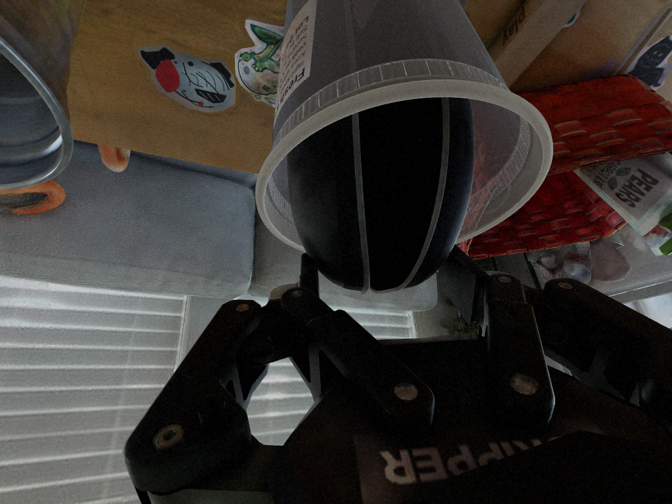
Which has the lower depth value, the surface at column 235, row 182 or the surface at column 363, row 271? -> surface at column 363, row 271
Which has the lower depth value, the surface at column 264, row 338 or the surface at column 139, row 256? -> surface at column 264, row 338
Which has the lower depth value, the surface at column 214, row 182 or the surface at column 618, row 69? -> surface at column 618, row 69
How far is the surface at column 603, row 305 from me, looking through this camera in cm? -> 10.6
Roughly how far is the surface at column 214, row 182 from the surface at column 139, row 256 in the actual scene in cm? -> 33.9
